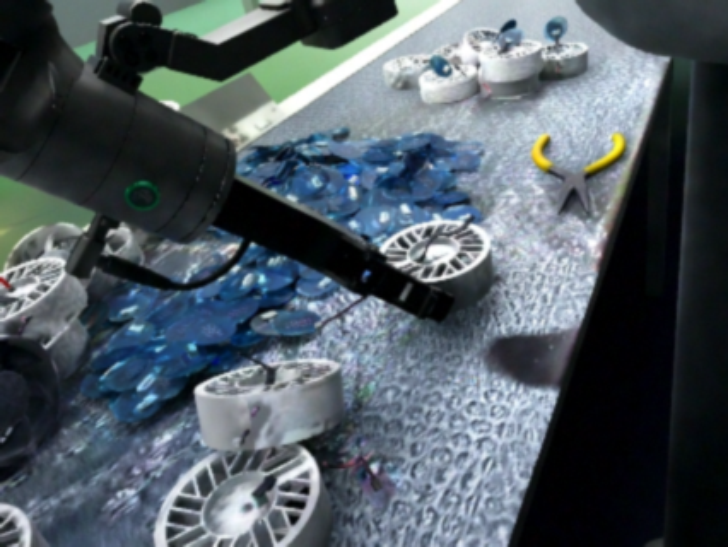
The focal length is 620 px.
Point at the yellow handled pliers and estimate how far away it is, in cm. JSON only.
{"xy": [568, 178], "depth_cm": 53.8}
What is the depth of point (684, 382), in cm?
22.6
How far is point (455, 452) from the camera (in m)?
0.32
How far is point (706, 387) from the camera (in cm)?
20.6
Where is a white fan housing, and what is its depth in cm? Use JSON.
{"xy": [253, 402], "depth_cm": 29.4}
